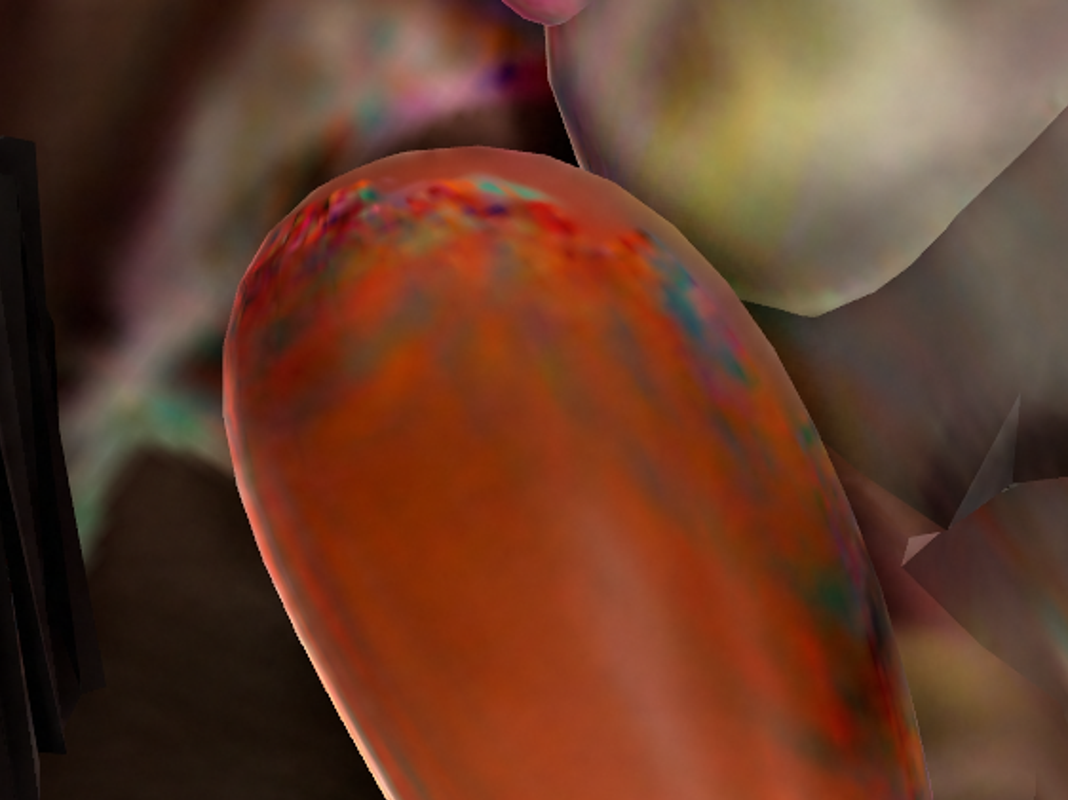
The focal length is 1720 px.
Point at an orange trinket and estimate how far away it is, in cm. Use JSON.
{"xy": [470, 584], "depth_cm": 8.2}
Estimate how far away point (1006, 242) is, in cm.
9.8
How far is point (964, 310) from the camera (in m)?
0.098
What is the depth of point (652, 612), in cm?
8.2
